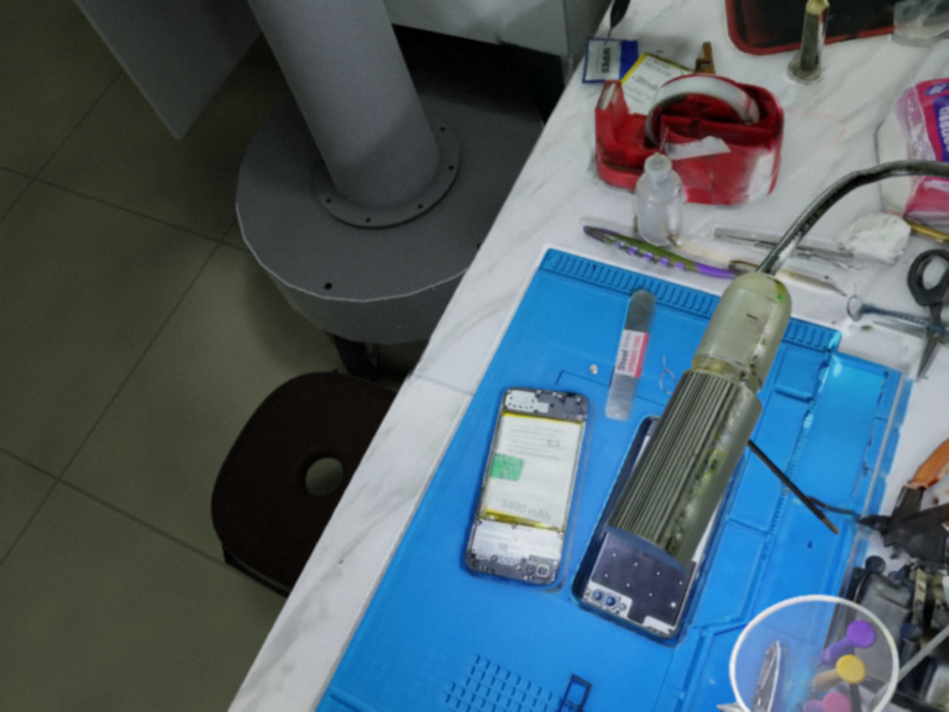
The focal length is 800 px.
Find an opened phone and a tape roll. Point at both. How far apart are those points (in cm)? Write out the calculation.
Opened phone: pixel (528, 456), depth ≈ 62.2 cm
Tape roll: pixel (685, 100), depth ≈ 63.9 cm
Difference in the image plane ≈ 31.0 cm
Depth difference = 63.9 − 62.2 = 1.7 cm
Distance = √(difference in the image plane² + depth difference²) = √(31.0² + 1.7²) = 31.0 cm
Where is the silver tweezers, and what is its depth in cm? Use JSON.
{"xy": [813, 249], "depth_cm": 66.6}
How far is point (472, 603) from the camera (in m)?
0.588
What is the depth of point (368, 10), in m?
1.016
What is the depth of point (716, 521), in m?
0.573
